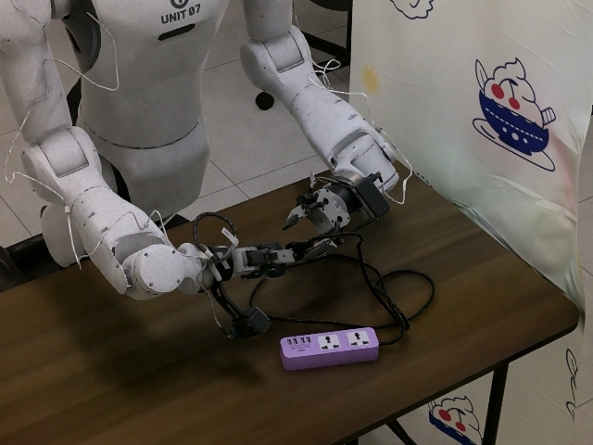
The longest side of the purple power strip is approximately 0.16 m.
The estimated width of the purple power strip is 0.06 m.
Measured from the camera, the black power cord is 2.18 m away.
